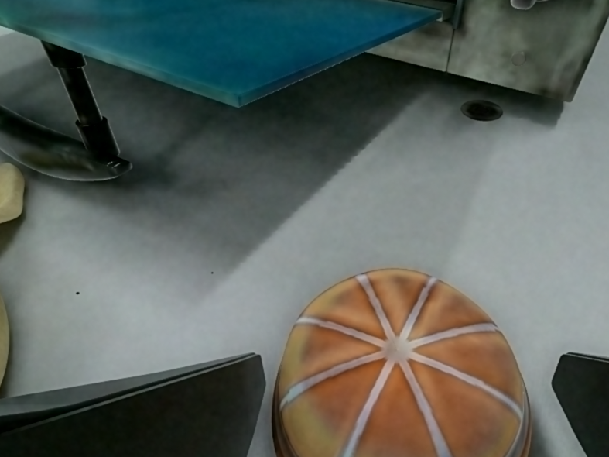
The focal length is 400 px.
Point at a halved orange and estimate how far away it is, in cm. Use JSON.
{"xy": [448, 417], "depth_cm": 7.0}
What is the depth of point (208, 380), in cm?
6.6
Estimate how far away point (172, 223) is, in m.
0.158
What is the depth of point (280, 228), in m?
0.157
